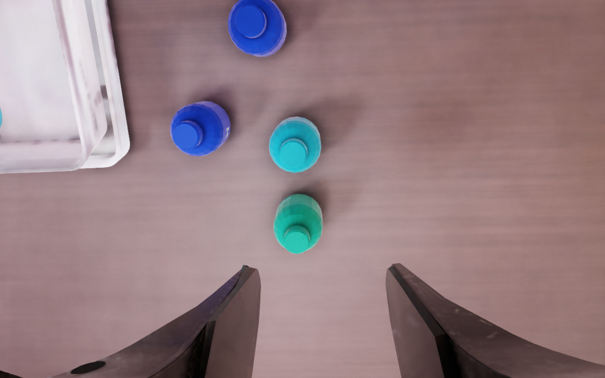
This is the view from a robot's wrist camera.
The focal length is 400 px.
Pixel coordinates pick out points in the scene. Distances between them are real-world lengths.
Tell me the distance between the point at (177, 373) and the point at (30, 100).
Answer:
0.206 metres.
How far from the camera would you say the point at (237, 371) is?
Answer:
0.109 metres.
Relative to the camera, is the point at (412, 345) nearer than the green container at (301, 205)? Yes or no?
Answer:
Yes.
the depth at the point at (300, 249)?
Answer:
0.198 metres.
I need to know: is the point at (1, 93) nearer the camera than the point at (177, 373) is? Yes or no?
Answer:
No.
